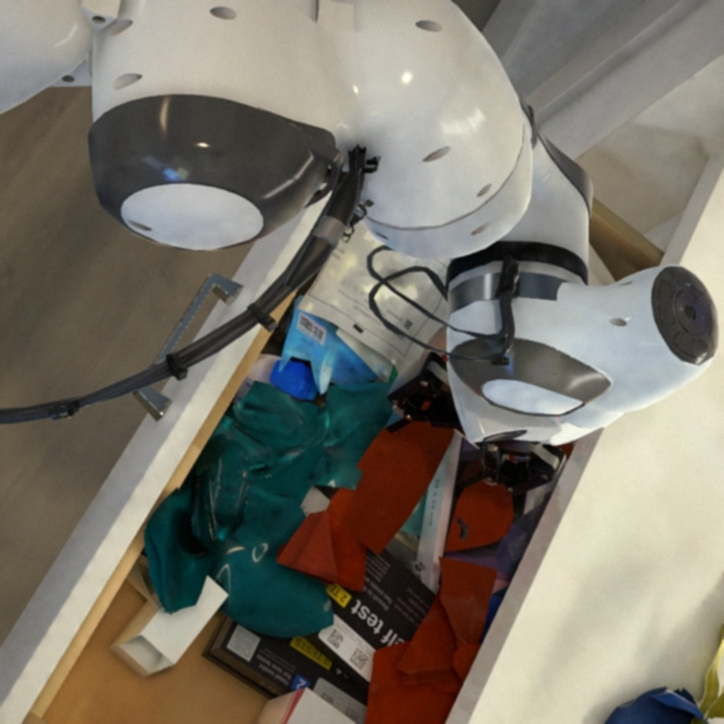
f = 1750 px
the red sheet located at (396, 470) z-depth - 1.50m
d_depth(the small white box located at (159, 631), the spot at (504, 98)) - 0.45m
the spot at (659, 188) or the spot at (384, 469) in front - the spot at (384, 469)
